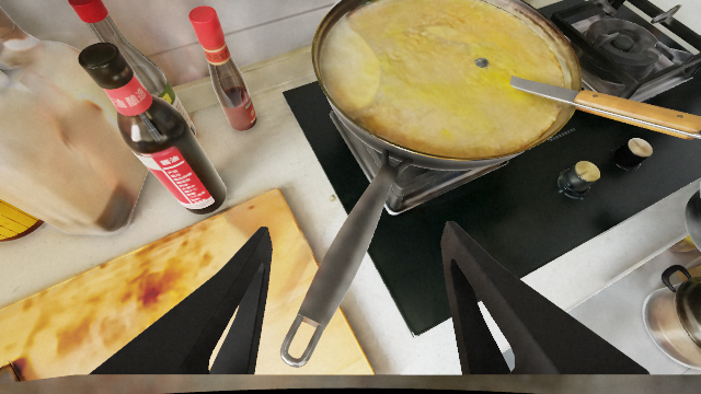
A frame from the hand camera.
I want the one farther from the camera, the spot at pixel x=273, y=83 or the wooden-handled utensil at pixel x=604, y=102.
I think the spot at pixel x=273, y=83.
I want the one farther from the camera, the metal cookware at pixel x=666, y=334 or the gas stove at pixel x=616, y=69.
I think the metal cookware.
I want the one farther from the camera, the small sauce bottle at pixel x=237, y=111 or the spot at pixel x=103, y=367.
I think the small sauce bottle at pixel x=237, y=111.
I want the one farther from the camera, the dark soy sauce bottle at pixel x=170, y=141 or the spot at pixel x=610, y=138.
I think the spot at pixel x=610, y=138.
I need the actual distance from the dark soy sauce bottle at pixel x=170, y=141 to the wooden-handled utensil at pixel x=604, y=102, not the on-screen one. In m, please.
It's about 0.452 metres.
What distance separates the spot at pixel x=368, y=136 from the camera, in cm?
Estimated at 35.2 centimetres.
